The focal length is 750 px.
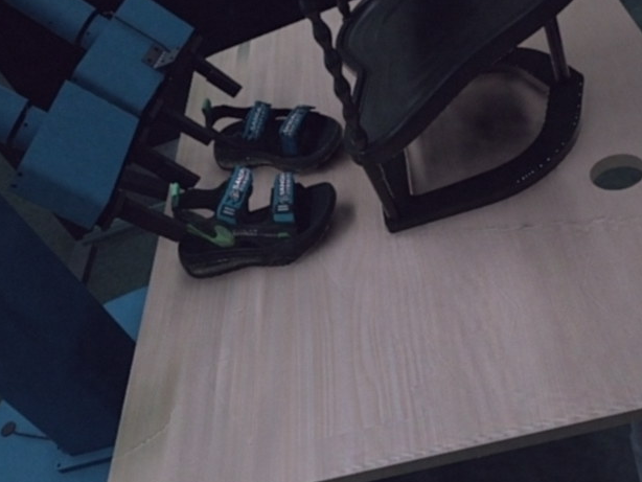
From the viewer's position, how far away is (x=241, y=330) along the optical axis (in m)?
0.74

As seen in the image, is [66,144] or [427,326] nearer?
[427,326]

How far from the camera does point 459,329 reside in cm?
63.8

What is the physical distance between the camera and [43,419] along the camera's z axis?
1.09 m

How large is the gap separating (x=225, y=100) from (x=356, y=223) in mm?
398

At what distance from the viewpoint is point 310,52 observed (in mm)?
1095

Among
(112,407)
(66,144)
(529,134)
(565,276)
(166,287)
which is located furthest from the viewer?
(112,407)

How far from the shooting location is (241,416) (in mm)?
665

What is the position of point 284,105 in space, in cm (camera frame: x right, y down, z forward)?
(-4.9, -18.4, 101.7)

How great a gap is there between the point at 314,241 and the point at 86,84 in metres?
0.31

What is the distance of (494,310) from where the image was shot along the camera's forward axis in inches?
25.13

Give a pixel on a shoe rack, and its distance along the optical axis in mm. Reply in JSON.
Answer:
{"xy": [398, 59], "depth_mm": 747}

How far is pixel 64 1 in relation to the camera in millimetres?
835

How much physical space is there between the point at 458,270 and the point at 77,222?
361 millimetres

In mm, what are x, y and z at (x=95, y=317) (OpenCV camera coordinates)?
(-327, 111, 1094)

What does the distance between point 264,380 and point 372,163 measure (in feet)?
0.73

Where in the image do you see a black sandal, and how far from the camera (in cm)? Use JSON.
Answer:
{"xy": [303, 222], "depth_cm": 78.1}

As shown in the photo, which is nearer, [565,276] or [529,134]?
[565,276]

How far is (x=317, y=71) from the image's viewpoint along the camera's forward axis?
1047 mm
